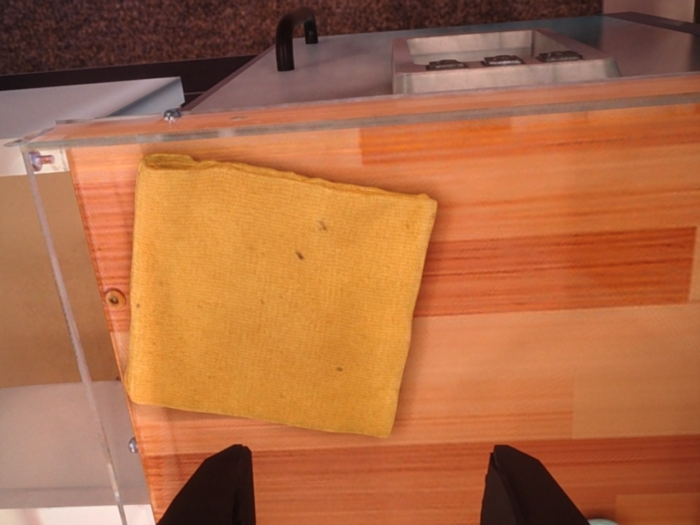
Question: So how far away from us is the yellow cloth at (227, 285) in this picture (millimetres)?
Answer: 250 millimetres

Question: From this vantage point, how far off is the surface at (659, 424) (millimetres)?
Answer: 275 millimetres

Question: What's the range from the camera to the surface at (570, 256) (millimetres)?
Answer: 250 millimetres

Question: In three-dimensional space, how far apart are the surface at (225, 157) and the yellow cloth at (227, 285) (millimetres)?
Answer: 45 millimetres

